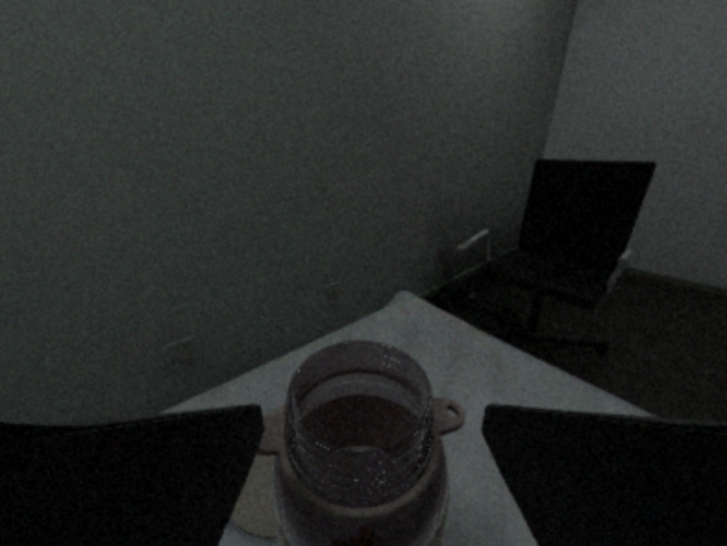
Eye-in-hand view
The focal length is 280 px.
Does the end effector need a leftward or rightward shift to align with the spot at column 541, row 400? right
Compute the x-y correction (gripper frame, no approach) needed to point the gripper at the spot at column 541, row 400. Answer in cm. 21.7 right; 19.0 down
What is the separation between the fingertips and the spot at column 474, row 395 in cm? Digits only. 31.6
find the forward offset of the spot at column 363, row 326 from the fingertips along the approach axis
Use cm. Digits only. 35.8
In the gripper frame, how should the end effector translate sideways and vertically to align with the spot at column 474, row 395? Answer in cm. 13.9 right; 18.9 down
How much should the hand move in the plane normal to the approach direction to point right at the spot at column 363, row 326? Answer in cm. 0.1 right; 17.9 down
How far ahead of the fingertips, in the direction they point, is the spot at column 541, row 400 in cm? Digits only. 20.3
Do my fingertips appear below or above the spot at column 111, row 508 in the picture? above
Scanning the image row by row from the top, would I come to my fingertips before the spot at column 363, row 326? no
